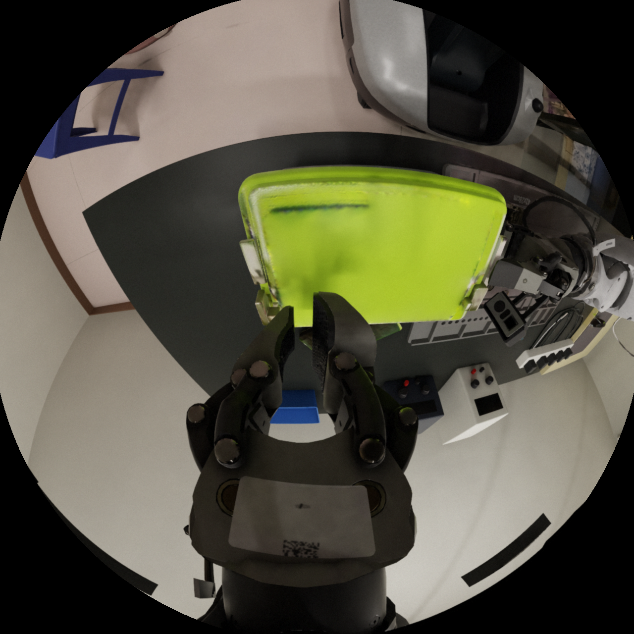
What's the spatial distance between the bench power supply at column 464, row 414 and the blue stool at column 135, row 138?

Estimated: 145.6 centimeters.

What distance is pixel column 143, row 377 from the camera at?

About 78.3 centimeters.

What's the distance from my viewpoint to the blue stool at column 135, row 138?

I'd say 49.0 centimeters.

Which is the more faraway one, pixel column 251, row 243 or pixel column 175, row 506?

My answer is pixel column 175, row 506.

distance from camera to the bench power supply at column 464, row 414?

Its depth is about 40.9 centimeters.

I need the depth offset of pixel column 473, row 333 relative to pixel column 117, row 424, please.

Roughly -25.8 centimeters.

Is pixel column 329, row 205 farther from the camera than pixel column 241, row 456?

yep

